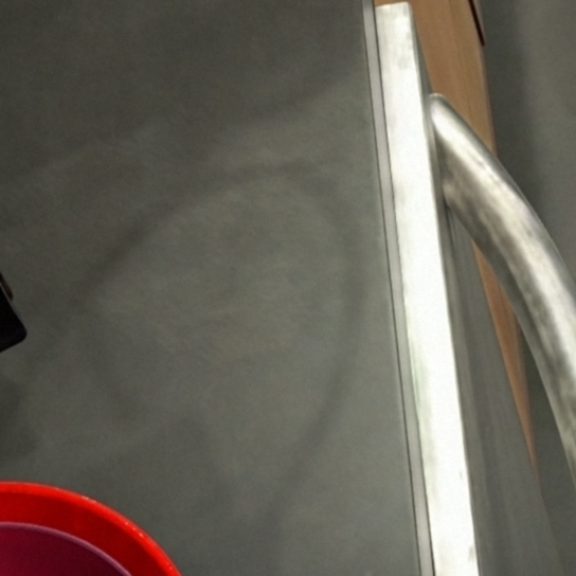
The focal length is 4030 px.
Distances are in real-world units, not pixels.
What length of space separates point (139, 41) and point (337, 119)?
7.7cm

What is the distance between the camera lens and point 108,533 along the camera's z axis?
47.10 inches

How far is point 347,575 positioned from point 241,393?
75 mm

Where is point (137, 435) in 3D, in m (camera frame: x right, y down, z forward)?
(-0.047, 0.046, 1.266)

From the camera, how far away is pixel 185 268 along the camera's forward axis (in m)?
1.29

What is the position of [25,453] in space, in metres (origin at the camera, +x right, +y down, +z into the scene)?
(-0.083, 0.052, 1.271)

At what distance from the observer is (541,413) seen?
2212mm

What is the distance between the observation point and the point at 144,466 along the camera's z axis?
1.26 meters

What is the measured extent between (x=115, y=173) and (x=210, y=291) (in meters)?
0.06

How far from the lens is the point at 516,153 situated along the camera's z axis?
230.0cm

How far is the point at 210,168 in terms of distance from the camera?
1.31 meters

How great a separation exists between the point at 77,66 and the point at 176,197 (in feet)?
0.21

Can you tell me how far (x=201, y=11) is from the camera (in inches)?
52.89

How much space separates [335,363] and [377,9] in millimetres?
169

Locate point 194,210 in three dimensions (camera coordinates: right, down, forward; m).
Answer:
(-0.030, -0.025, 1.304)

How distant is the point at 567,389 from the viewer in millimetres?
1339

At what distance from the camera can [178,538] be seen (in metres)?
1.25
